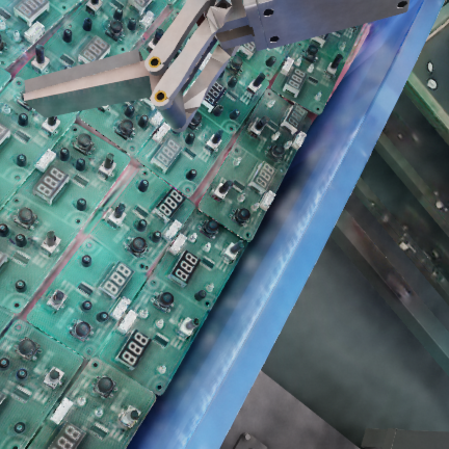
The circuit panel located at (83, 302): how wide?
Somewhere near 5.1 centimeters.

i need the depth for the circuit panel located at (83, 302)
About 37.3 centimeters.

how long is the thing, the circuit panel located at (83, 302)
13.8 centimeters, roughly.

